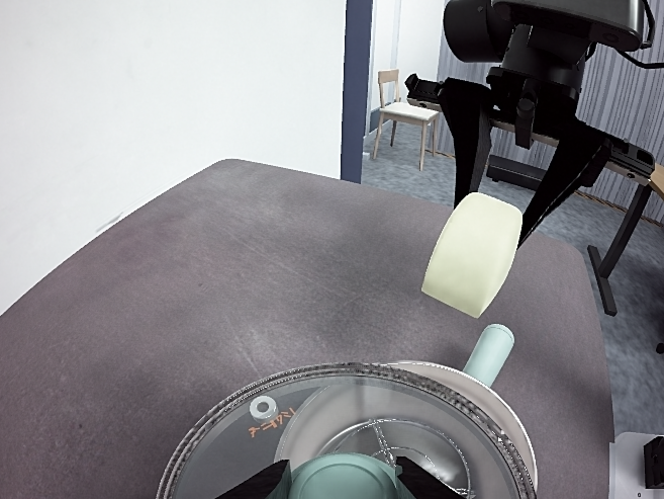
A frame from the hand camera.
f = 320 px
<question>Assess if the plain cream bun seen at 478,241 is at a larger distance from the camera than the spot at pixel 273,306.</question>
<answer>no</answer>
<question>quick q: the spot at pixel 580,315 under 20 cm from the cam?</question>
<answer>no</answer>
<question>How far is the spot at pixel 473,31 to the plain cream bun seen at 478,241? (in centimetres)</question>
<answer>I'd say 17.7 cm.</answer>
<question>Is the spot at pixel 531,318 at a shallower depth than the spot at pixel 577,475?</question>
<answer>no</answer>
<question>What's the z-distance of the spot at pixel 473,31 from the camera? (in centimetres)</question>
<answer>Maybe 19.3 cm.</answer>
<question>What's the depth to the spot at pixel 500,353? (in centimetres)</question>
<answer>It's 23.1 cm away.</answer>
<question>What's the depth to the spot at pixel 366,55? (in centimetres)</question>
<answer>The depth is 127.5 cm.</answer>
